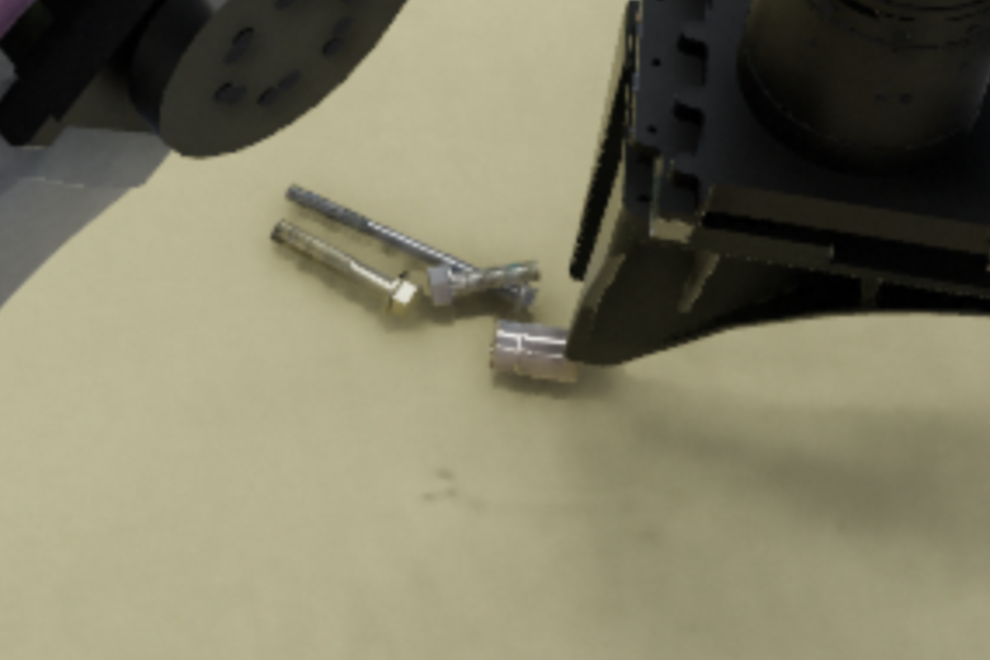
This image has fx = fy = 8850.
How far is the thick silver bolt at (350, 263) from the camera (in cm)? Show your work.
Real size ≈ 4.0 cm
Endpoints: (282, 219), (416, 306)
Size in the image = √((416 − 282)² + (306 − 219)²) = 160 px
Distance = focal length × real size ÷ size in the image = 8850 × 4.0 ÷ 160 = 221.2 cm
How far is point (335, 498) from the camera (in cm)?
209.0
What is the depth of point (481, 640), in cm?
207.3
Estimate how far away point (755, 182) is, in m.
2.007
